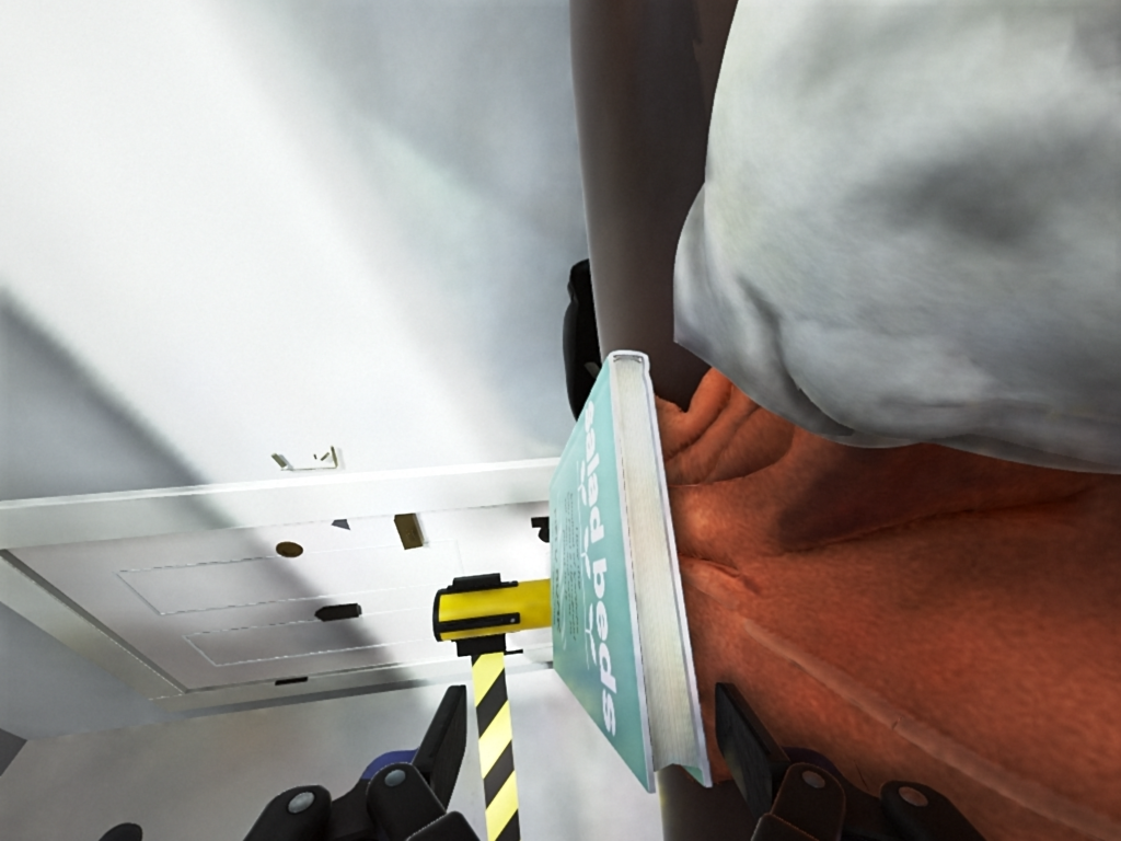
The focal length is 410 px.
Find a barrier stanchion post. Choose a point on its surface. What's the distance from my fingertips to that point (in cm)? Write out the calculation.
Where the fingertips would meet: pixel (588, 688), depth ≈ 15.4 cm
Barrier stanchion post: pixel (492, 613), depth ≈ 52.9 cm
Forward = object depth - fingertip depth = 52.9 - 15.4 = 37.5 cm
Right of the fingertips ≈ -10.0 cm
Down from the fingertips ≈ 15.0 cm
Total distance = sqrt(forward^2 + right^2 + down^2) = sqrt(37.5^2 + (-10.0)^2 + 15.0^2) = 41.6 cm
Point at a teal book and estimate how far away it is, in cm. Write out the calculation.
Position in the image: (609, 487)
Opposite edges: (584, 404), (641, 784)
Span in pixels = sqrt((641 - 584)^2 + (784 - 404)^2) = 384 px
Actual span ≈ 16.4 cm
Distance from the camera = focal length * actual span / span in pixels = 410 * 16.4 / 384 = 17.5 cm
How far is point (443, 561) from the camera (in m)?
1.152
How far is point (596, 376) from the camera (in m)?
0.555
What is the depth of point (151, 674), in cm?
127.5
